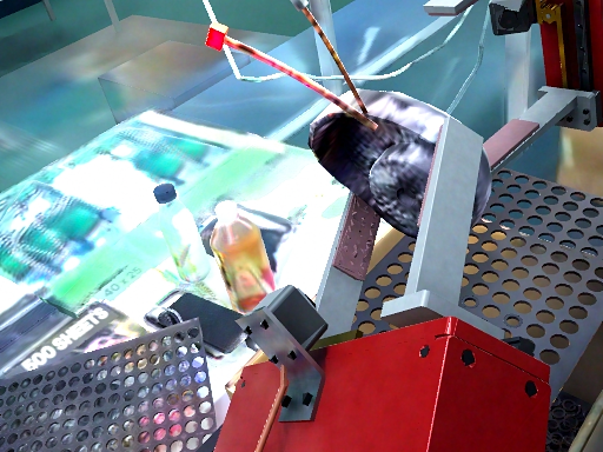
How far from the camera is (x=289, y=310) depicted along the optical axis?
23.7 cm

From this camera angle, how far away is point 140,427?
0.720 meters

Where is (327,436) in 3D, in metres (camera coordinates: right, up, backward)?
(0.009, -0.073, -0.213)

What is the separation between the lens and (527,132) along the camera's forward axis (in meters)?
0.377

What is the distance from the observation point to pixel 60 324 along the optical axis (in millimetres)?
947

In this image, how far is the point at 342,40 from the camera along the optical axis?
1.720 m

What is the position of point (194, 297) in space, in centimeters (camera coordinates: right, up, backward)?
(-15.4, -10.3, -89.1)

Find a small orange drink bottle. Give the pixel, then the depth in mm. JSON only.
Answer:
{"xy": [242, 260], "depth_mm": 782}

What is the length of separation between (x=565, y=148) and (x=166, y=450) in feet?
2.398

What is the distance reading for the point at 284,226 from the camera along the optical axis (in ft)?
2.934

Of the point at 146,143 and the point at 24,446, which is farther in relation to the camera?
the point at 146,143

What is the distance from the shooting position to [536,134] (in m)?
0.381

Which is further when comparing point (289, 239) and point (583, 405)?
point (289, 239)

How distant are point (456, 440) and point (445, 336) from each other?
3.0 cm

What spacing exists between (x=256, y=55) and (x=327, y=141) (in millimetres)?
67

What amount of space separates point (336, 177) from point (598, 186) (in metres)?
0.780

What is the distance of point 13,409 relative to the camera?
783mm

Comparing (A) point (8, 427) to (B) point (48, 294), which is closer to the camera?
(A) point (8, 427)
